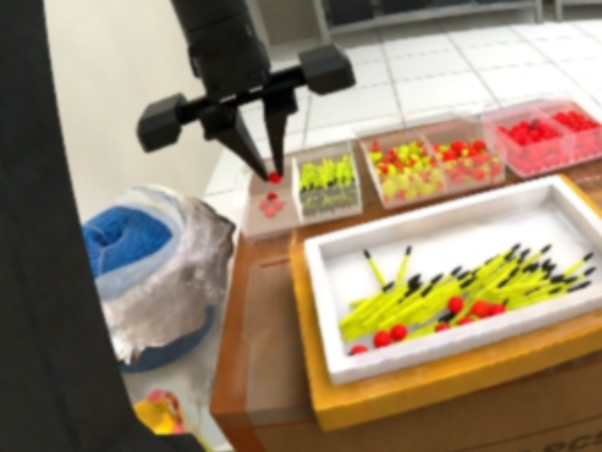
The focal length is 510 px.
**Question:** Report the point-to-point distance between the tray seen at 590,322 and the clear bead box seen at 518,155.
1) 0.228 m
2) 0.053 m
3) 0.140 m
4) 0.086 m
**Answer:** 1)

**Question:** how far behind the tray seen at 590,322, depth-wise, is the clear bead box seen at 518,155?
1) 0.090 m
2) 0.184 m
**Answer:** 2)

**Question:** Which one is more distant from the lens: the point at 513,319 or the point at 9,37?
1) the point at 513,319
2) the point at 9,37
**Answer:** 1)

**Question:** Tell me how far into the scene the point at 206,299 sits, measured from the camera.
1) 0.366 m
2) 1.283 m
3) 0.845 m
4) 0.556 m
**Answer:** 4)

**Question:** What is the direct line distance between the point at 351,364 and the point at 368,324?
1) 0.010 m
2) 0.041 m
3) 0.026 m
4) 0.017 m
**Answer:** 2)

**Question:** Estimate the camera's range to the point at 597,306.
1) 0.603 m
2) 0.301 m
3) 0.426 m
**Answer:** 2)

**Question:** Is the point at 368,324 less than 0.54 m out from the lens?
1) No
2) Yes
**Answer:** 2)

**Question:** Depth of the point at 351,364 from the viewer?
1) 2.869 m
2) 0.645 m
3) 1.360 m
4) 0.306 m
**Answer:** 4)

